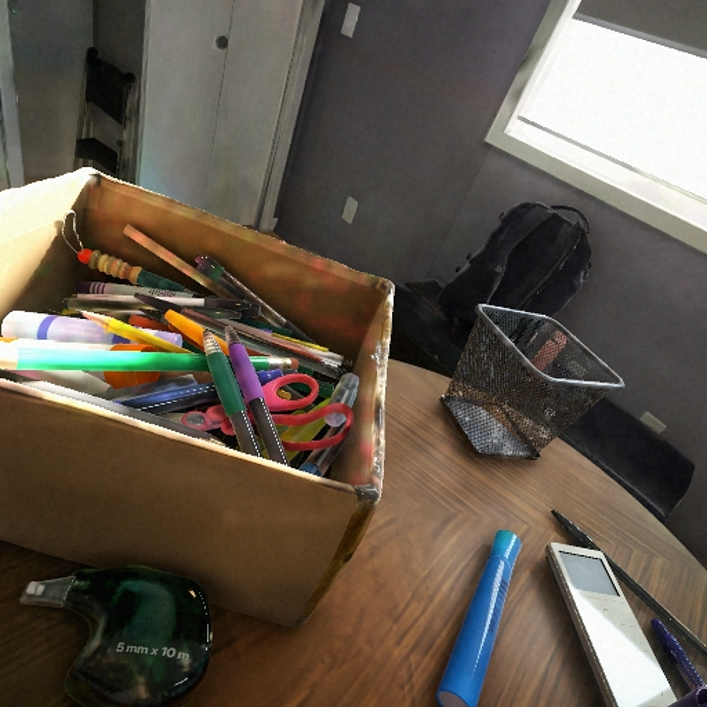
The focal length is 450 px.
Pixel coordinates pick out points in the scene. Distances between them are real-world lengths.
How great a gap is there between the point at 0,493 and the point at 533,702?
0.28 m

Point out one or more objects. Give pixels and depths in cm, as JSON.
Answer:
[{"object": "green writing utensil", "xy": [75, 361], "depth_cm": 20.5}, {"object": "mesh pen holder", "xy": [466, 430], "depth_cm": 38.5}, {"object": "green pen", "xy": [227, 390], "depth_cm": 23.9}, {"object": "white remote", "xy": [619, 655], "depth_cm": 25.7}, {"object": "backpack", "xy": [543, 269], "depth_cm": 161.9}, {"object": "blue marker", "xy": [468, 655], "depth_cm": 22.7}]

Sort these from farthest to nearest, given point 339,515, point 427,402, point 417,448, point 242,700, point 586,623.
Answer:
point 427,402, point 417,448, point 586,623, point 242,700, point 339,515

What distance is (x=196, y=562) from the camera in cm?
20.7

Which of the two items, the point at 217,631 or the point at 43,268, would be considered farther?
the point at 43,268

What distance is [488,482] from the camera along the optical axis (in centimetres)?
35.9

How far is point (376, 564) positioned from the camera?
10.60 inches

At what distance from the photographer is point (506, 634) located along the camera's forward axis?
262mm

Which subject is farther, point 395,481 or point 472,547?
point 395,481

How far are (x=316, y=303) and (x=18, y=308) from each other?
198 millimetres

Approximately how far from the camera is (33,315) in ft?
0.89

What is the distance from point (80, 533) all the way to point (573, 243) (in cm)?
159.6

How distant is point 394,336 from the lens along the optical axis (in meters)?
1.74

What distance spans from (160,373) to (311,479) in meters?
0.15

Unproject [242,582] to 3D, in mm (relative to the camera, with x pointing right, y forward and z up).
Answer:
(-52, 208, -106)

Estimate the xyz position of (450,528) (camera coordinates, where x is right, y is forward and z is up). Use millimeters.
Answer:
(67, 310, -120)

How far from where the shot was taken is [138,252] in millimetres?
343

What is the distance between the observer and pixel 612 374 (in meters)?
0.35
